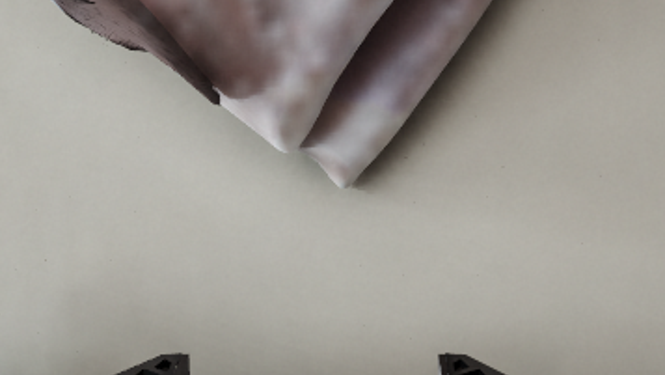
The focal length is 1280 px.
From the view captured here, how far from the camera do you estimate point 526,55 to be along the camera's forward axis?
320mm

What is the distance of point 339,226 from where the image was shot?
1.086 feet

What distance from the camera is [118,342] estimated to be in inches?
13.69

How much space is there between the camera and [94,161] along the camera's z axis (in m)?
0.356

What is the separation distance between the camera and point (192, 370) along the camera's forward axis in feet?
1.115

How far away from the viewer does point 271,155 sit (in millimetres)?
339

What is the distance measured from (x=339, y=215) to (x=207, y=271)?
0.040 metres

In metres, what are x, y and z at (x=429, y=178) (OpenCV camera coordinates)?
(0.025, -0.002, 0.325)

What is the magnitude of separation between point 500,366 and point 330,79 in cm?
8.2

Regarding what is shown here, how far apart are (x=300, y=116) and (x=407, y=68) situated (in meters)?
0.029

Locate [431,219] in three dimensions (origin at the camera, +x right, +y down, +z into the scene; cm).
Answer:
(2.5, 0.8, 32.3)

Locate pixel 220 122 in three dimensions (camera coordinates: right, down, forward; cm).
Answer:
(-3.0, -1.8, 34.5)

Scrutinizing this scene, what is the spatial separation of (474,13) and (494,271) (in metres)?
0.064

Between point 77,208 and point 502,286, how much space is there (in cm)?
12.1

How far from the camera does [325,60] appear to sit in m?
0.308

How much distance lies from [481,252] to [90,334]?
0.363 feet

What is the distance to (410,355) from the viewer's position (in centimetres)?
32.2

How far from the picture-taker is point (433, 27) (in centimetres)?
31.5
